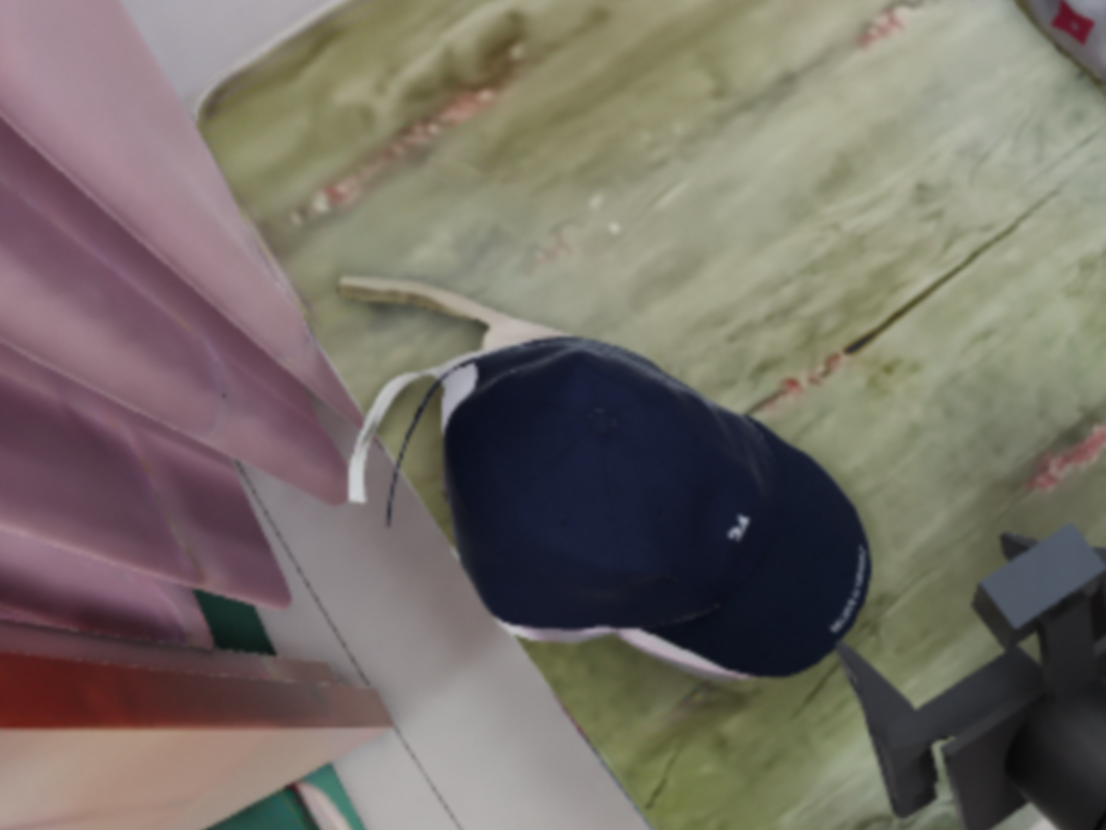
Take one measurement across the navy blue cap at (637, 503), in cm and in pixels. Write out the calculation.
Actual span ≈ 16.3 cm
Opposite edges: (611, 628), (665, 372)
Apparent span = √((665 − 611)² + (628 − 372)²) = 262 px
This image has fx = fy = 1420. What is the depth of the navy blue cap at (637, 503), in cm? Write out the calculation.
Depth = focal length × actual span ÷ apparent span = 1420 × 16.3 ÷ 262 = 88.3 cm
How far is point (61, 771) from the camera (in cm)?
75.6
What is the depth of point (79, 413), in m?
1.029
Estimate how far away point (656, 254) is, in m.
1.008
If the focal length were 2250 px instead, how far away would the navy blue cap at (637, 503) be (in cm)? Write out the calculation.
Depth = focal length × actual span ÷ apparent span = 2250 × 16.3 ÷ 262 = 140.0 cm
